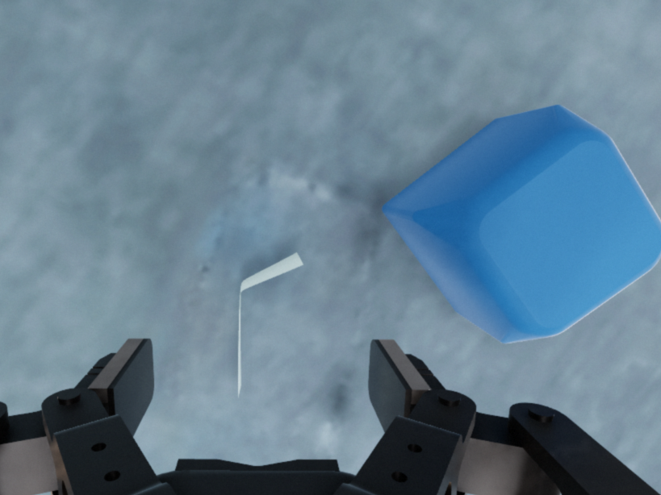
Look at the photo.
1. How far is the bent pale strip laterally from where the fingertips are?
right by 0.9 cm
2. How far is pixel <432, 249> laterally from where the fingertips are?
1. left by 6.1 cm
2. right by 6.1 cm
2.
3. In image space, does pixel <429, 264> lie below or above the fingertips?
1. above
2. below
1.
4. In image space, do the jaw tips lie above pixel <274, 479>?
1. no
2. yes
2.
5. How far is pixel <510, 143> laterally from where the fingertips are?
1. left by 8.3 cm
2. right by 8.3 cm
2.
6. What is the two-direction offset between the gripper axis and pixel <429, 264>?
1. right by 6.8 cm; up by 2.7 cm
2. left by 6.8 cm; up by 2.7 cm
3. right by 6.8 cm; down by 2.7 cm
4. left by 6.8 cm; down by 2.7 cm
1.
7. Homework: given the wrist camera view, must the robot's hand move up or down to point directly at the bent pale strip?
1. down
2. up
2.
